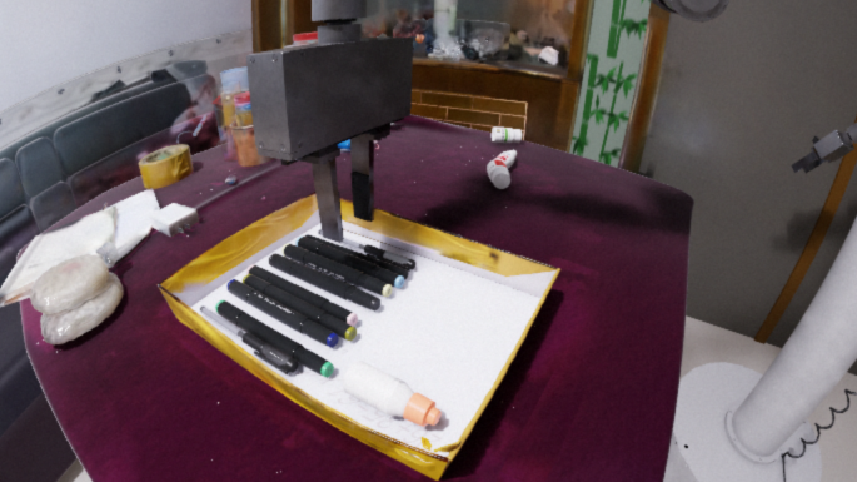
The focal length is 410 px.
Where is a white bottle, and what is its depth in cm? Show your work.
Position in the image: (358, 378)
Edges: (368, 405), (385, 372)
Span in the image = √((385 - 368)² + (405 - 372)²) = 37 px
Real span ≈ 2.7 cm
Depth = focal length × real span / span in the image = 410 × 2.7 / 37 = 29.9 cm
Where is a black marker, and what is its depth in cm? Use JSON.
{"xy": [270, 334], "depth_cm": 32.7}
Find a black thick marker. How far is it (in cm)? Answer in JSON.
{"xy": [285, 267], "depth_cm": 40.9}
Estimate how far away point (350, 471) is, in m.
0.256
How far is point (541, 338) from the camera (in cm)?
37.2
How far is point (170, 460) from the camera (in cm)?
23.8
